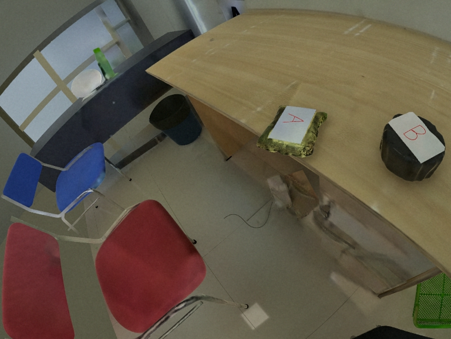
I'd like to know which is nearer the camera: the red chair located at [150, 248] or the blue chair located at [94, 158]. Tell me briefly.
Closer: the red chair
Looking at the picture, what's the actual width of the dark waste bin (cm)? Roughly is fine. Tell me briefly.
Approximately 26cm.
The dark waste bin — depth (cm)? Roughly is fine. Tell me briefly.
148cm.
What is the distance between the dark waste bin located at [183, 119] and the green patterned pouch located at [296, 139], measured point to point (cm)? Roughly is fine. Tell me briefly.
Estimated: 129cm.
